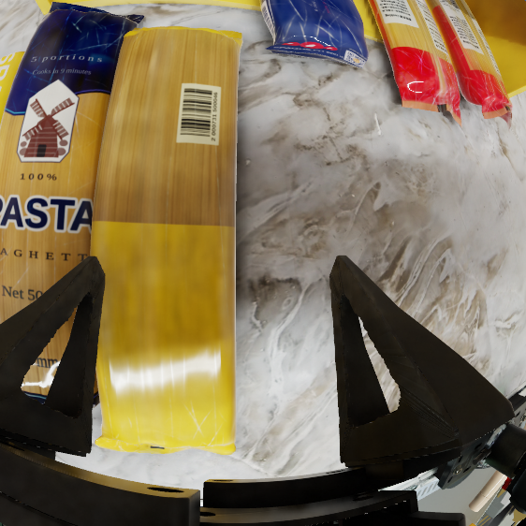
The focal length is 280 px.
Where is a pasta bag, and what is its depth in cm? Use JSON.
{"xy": [69, 109], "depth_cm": 13.4}
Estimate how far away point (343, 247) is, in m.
0.180
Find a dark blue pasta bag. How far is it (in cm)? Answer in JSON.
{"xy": [328, 22], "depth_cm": 14.6}
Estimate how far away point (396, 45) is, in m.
0.172
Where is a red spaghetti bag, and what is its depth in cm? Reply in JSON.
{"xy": [411, 67], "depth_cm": 17.0}
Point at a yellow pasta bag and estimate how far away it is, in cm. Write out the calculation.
Location: (181, 73)
Edges: (90, 238), (235, 241)
Size in pixels = √((235 - 90)² + (241 - 238)²) = 145 px
Real size ≈ 7.8 cm
Depth = focal length · real size / size in pixels = 280 · 7.8 / 145 = 15.1 cm
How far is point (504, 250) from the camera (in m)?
0.211
